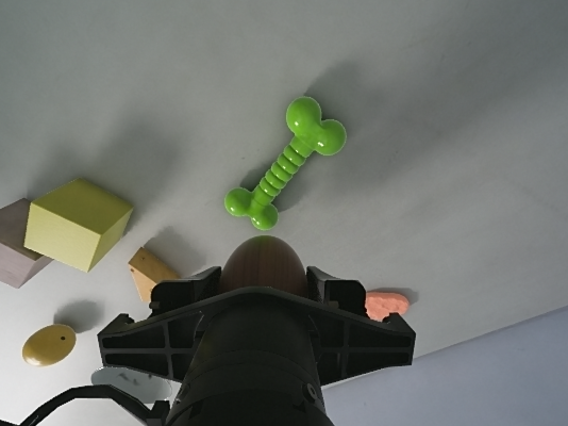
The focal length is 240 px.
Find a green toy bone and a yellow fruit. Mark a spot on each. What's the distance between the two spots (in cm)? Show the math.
Green toy bone: at (306, 108), depth ≈ 19.2 cm
Yellow fruit: at (59, 340), depth ≈ 35.6 cm
Offset across the image ≈ 43.8 cm
Depth offset = 35.6 - 19.2 = 16.4 cm
Total distance = sqrt(offset across the image^2 + depth offset^2) = sqrt(43.8^2 + 16.4^2) = 46.8 cm
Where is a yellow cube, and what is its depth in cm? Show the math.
Pixel: (82, 241)
Edges: (58, 260), (91, 183)
Size in pixels = sqrt((91 - 58)^2 + (260 - 183)^2) = 84 px
Real size ≈ 8.5 cm
Depth = focal length * real size / size in pixels = 240 * 8.5 / 84 = 24.3 cm
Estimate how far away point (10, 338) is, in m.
0.416
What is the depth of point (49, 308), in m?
0.372
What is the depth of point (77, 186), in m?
0.244
